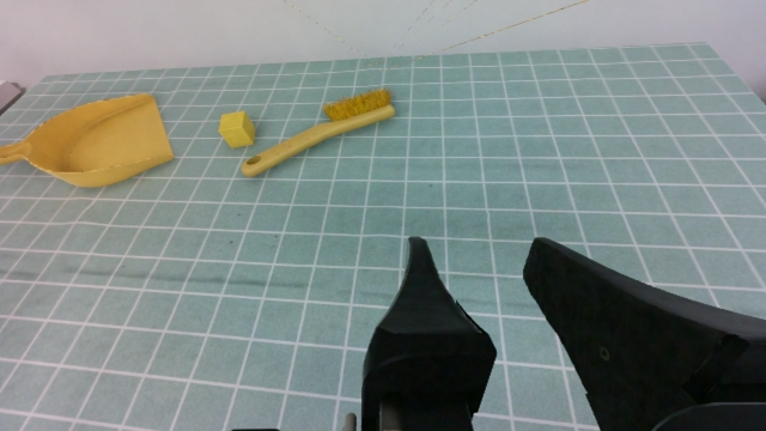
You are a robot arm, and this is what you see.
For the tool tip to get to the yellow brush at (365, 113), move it 2 inches left, 1 inch up and 13 inches forward.
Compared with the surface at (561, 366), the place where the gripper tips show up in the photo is higher.
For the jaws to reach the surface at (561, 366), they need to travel 4 inches right, 6 inches down and 2 inches forward.
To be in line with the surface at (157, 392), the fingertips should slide 10 inches left.
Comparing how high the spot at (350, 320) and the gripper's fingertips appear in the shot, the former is lower.
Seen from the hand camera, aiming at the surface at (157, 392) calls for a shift down.
